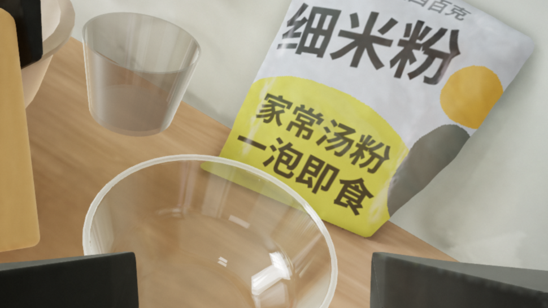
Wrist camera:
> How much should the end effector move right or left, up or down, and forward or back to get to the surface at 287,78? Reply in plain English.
0.006 metres to the right, 0.013 metres up and 0.260 metres forward in the gripper frame.
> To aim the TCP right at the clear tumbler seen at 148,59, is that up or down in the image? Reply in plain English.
It has to go up to point at the clear tumbler seen at 148,59.
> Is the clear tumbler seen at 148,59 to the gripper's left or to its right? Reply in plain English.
I'd say left.
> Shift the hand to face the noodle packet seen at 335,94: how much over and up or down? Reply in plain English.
Move 0.037 metres to the right and 0.005 metres up to align with the noodle packet seen at 335,94.
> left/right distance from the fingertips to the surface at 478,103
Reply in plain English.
0.118 metres to the right to line up with the surface at 478,103.
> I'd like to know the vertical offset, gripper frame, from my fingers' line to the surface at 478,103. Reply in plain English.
Shift 0.003 metres up to line up.
